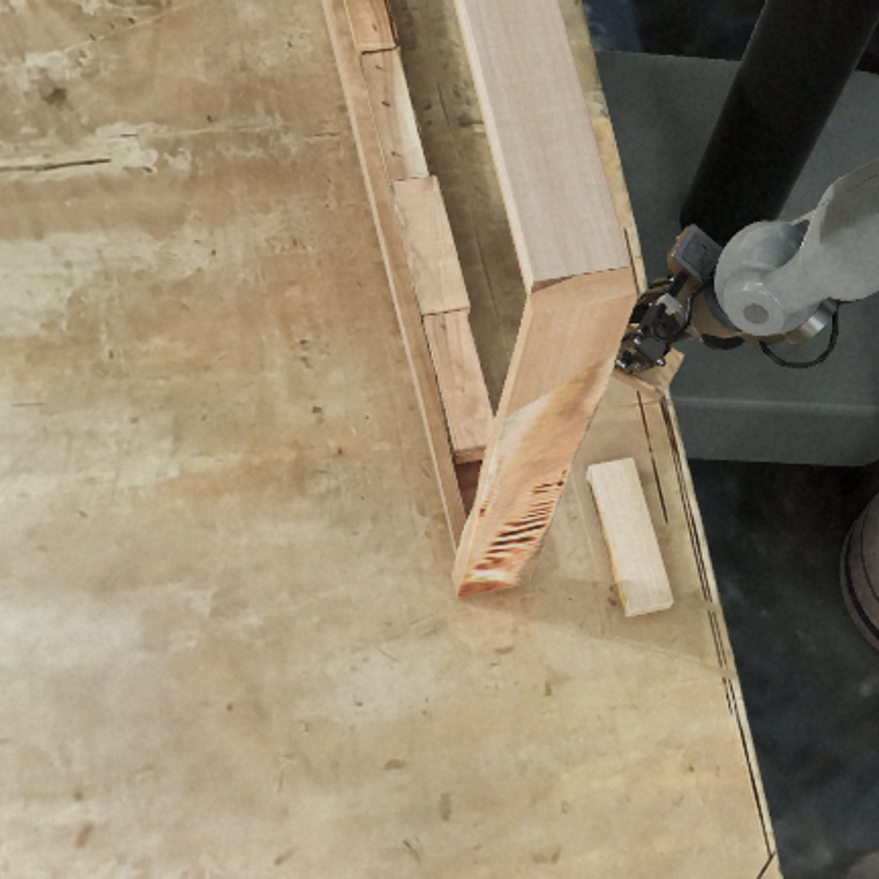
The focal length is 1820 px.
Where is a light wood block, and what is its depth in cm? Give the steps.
Position in the image: (637, 568)
Edges: (609, 462), (650, 612)
Apparent size = √((650 - 609)² + (612 - 462)²) = 156 px
Real size ≈ 16.0 cm
Depth = focal length × real size / apparent size = 1820 × 16.0 / 156 = 186.7 cm
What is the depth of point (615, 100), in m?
2.645
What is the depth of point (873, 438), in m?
2.592
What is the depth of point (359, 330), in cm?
188.9
